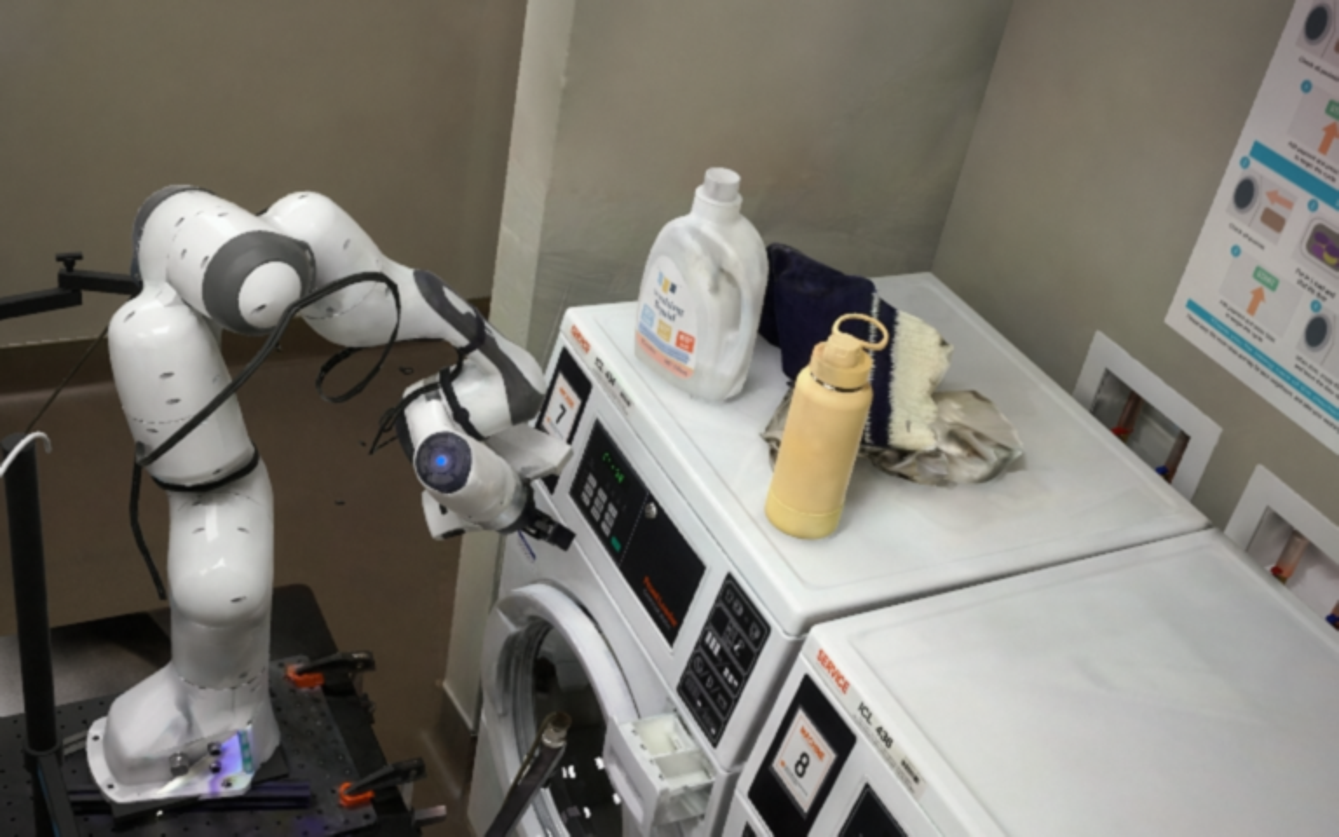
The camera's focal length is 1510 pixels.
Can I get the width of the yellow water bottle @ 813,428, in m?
The true width of the yellow water bottle @ 813,428 is 0.09 m.

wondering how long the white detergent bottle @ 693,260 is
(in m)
Physically, the white detergent bottle @ 693,260 is about 0.27 m in length.

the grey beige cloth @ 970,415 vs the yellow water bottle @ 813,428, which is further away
Comparing the yellow water bottle @ 813,428 and the grey beige cloth @ 970,415, the more distant object is the grey beige cloth.

